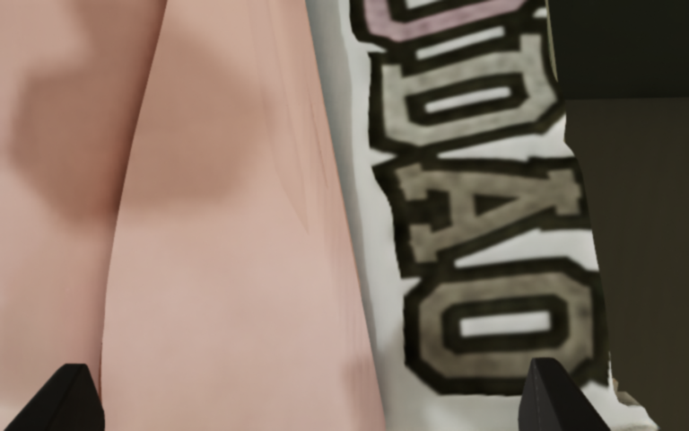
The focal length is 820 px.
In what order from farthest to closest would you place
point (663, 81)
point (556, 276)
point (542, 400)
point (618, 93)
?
point (618, 93) > point (663, 81) > point (556, 276) > point (542, 400)

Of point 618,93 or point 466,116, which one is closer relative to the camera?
point 466,116

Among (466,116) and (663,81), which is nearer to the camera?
(466,116)

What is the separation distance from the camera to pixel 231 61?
15.8 centimetres

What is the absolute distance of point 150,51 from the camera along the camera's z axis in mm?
164

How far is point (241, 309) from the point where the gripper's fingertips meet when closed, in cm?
4.8

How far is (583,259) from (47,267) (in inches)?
4.34

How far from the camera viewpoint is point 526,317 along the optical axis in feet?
0.509

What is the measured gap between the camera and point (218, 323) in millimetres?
158

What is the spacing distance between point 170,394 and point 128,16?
0.076 m

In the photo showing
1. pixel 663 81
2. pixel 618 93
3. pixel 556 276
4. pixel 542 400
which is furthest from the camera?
pixel 618 93

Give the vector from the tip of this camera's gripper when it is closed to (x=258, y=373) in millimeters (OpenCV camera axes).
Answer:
(-11, 7, 46)

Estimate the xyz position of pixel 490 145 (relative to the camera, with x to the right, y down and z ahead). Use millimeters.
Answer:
(29, -14, 161)

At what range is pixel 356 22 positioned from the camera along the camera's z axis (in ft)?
0.549

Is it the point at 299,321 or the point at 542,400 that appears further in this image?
the point at 299,321

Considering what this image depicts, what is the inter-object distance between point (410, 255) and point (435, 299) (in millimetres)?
10

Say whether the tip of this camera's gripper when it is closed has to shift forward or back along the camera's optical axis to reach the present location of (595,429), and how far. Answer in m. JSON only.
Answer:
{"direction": "back", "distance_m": 0.021}

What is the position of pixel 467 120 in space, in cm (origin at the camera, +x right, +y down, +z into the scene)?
(2.4, -1.9, 16.1)

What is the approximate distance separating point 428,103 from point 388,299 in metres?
0.040

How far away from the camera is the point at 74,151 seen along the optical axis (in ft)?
0.557

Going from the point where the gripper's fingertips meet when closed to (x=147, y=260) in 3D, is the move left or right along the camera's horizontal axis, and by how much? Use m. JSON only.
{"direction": "left", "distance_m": 0.033}

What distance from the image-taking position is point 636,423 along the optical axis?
14.9 cm

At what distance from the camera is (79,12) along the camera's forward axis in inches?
6.62

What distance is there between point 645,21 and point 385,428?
797 millimetres

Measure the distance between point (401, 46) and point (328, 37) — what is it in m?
0.016

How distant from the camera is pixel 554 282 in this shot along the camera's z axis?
0.507ft

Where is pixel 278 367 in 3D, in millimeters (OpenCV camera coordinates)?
(-13, 29, 158)
